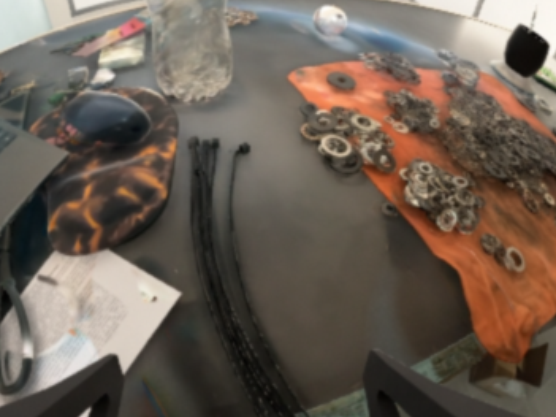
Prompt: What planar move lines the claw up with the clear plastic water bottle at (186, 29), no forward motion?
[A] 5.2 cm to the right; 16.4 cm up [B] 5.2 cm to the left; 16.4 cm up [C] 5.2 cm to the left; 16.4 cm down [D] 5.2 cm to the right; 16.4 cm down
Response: [B]

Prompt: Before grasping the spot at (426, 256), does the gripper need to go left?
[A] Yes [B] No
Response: [B]

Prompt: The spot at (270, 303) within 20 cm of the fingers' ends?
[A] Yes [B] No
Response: [A]

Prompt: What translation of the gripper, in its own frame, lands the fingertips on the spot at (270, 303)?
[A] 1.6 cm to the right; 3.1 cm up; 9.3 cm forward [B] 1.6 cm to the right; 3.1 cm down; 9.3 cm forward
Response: [B]

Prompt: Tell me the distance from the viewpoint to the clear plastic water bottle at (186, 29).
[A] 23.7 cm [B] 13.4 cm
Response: [A]

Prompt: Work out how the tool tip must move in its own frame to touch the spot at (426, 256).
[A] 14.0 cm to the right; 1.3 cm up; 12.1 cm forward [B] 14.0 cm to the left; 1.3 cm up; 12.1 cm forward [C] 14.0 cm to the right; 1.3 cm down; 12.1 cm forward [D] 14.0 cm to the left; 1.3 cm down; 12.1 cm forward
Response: [C]

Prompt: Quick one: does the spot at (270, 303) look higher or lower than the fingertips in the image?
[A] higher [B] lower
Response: [A]

